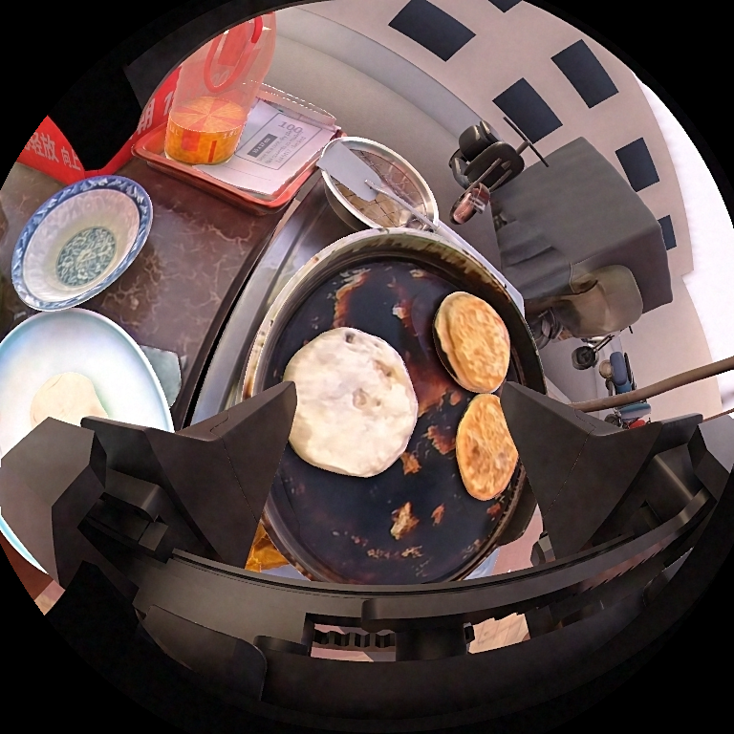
In terms of distance from the camera, does the blue patterned bowl located at (86, 261) exceed the metal spatula located at (367, 182)?
Answer: No
In terms of distance from the camera, does the spot at (517, 527) exceed the pale pancake located at (359, 380)?
Answer: Yes
In terms of distance from the camera, does the spot at (301, 398) exceed the spot at (410, 449)?
Answer: No
In terms of distance from the camera, does the spot at (252, 530) exceed the white printed papers located at (269, 161)?
Answer: No
